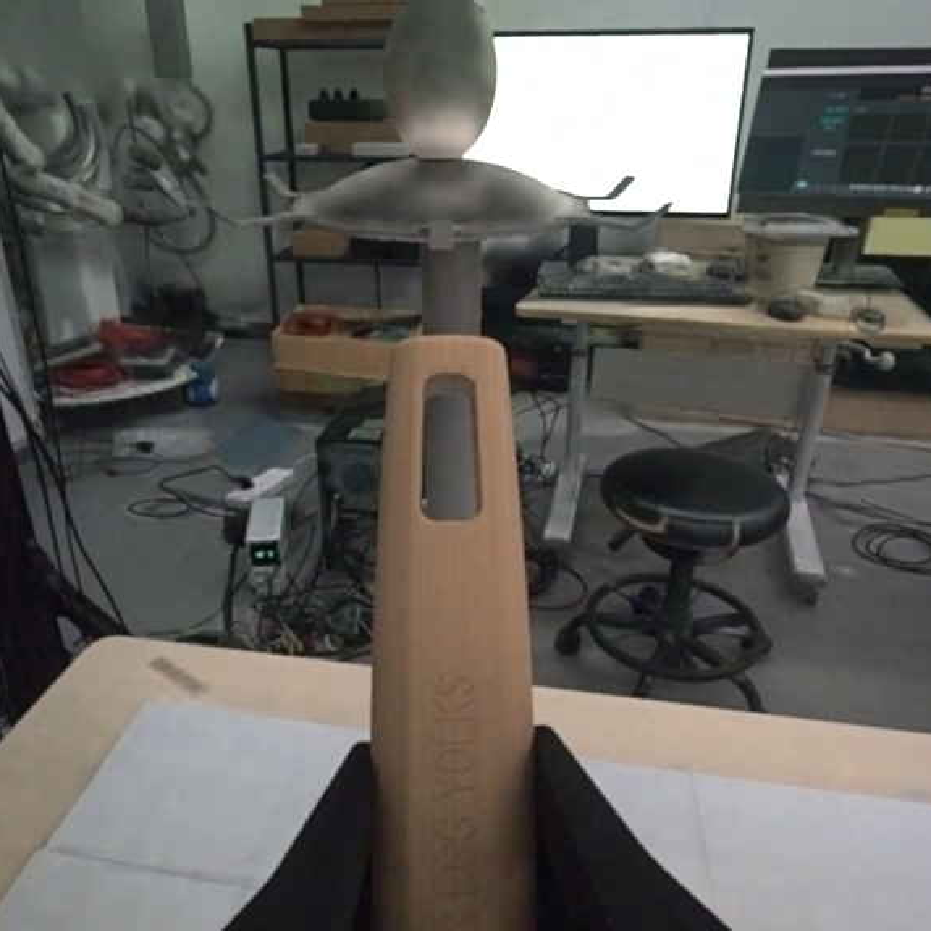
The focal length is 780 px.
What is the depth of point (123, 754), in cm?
53.6
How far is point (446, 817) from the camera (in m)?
0.102
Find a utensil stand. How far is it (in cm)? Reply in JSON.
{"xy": [451, 86], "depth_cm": 19.3}
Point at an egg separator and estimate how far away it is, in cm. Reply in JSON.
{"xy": [454, 707], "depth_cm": 10.4}
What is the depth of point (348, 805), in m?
0.094
